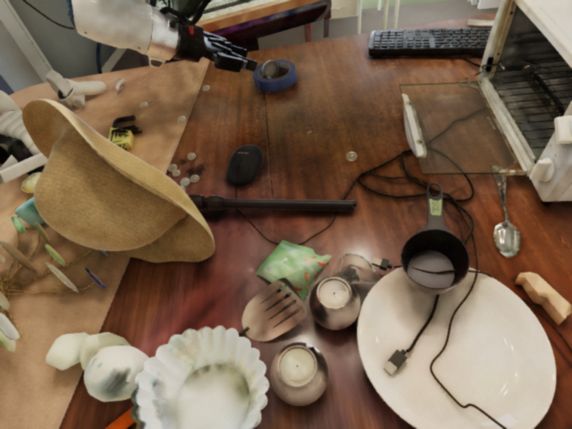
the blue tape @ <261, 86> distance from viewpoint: 88.9 centimetres.
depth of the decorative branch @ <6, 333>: 42.1 centimetres.
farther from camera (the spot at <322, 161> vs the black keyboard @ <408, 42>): The black keyboard @ <408, 42>.
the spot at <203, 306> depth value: 53.9 centimetres.
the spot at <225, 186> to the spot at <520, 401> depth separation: 29.7 centimetres.
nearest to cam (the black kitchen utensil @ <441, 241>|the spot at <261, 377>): The spot at <261, 377>.
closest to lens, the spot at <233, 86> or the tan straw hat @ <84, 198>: The tan straw hat @ <84, 198>.
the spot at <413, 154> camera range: 69.1 centimetres.
